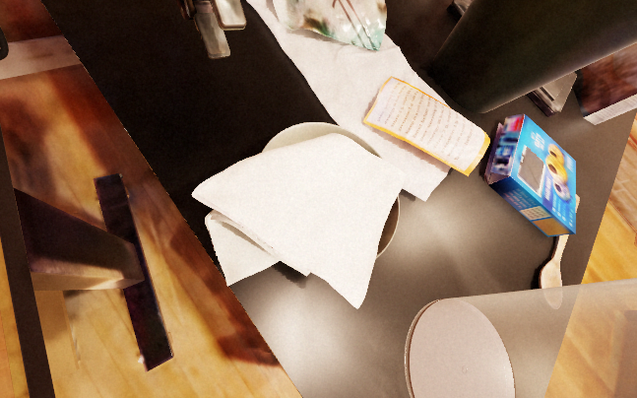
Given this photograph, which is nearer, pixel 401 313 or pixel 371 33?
pixel 401 313

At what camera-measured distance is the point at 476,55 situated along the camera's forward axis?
1.380 ft

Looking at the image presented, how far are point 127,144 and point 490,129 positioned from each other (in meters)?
1.222

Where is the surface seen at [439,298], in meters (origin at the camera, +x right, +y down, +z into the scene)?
(0.160, 0.132, 0.327)

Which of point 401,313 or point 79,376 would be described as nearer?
point 401,313

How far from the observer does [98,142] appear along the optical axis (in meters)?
0.892

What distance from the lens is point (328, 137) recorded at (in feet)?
0.874

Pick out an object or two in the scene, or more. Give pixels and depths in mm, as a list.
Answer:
- blue snack box [535,158]: 457 mm
- white cloth [306,215]: 205 mm

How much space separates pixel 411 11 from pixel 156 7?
1.774ft

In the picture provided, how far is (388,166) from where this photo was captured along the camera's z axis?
279 millimetres

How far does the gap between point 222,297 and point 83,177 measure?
2.232 ft

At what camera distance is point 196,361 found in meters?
0.796

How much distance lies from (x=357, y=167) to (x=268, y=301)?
0.175m

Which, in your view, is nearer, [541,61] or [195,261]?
[541,61]

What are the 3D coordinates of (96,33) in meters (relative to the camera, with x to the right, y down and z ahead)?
(-0.270, -0.202, 0.271)

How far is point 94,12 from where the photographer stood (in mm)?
277

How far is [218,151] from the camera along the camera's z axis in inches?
10.99

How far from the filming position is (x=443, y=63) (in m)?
0.481
